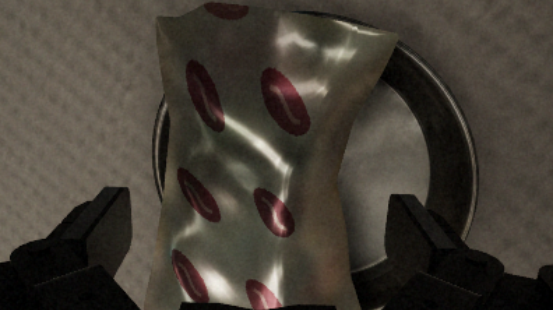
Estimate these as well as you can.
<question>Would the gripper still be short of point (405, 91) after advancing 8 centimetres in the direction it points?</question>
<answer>No</answer>
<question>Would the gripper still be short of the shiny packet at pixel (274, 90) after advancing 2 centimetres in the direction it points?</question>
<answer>No</answer>
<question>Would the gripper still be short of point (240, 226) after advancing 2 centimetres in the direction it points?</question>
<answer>No</answer>
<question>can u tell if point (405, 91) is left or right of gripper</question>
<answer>Right</answer>
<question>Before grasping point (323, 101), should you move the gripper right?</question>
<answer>Yes</answer>
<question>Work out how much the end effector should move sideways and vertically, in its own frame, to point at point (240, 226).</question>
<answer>Left: 0.7 centimetres and down: 1.1 centimetres</answer>
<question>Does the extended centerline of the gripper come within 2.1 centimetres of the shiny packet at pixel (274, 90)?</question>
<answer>No</answer>
